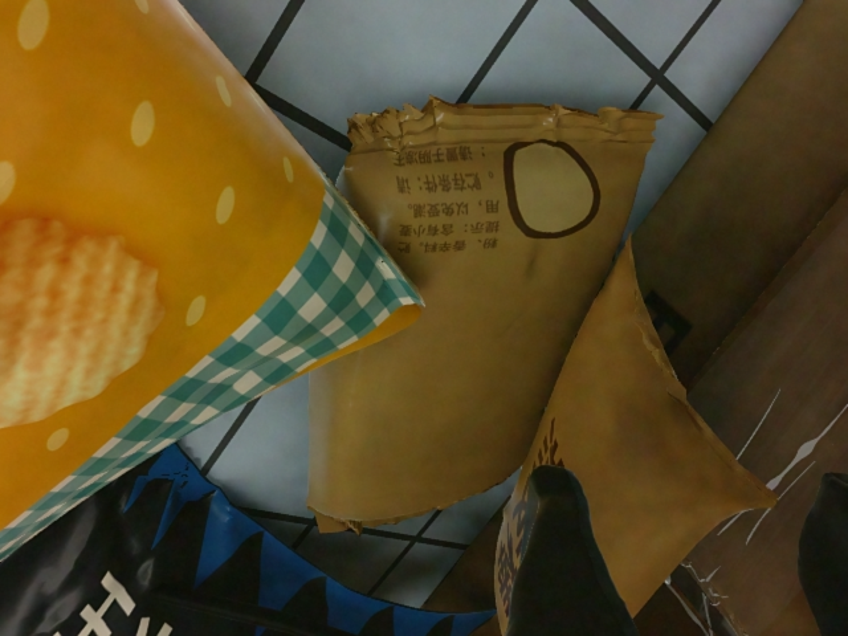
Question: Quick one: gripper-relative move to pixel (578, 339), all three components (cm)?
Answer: left by 0.9; up by 1.1; forward by 4.5

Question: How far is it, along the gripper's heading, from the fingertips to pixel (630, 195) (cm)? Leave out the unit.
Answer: 6.0

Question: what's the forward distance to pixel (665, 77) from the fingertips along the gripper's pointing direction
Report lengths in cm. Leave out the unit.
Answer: 8.3

